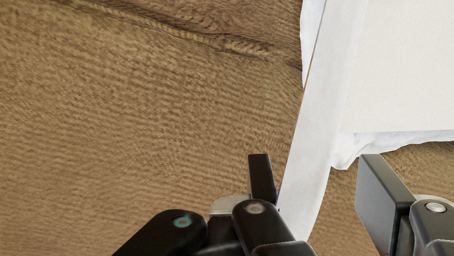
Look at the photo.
Which way, and how far, should the hand shift sideways to be centered on the surface at [350, 224], in m? No need to be exact. Tell me briefly.
Just about 0.06 metres right.
how much to move the arm left or right and up or down so it lines up with the surface at [32, 6]
I need it in m. No need to be exact. Answer in a sentence.
I'd say 0.13 metres left and 0.05 metres up.
In the image from the wrist camera, what shift lines the gripper up on the surface at [72, 243], in m? No need to be exact. Tell me briefly.
About 0.12 metres left and 0.09 metres down.
